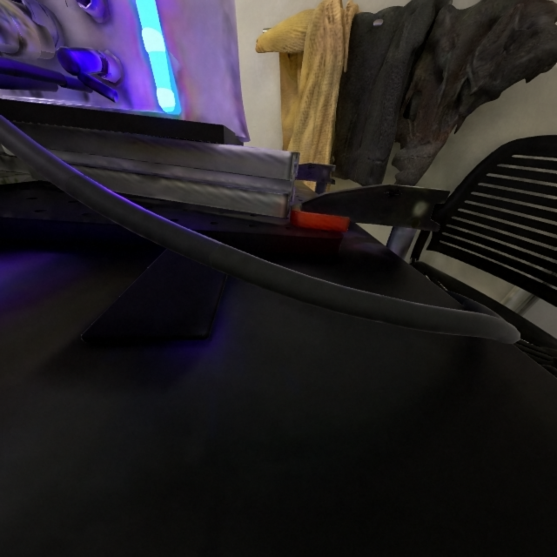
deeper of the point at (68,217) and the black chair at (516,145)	The black chair at (516,145)
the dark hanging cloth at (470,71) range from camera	47 cm
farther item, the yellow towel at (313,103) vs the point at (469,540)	The yellow towel at (313,103)
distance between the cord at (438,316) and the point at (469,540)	4 cm
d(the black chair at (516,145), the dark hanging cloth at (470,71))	23 cm
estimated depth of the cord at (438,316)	4 cm
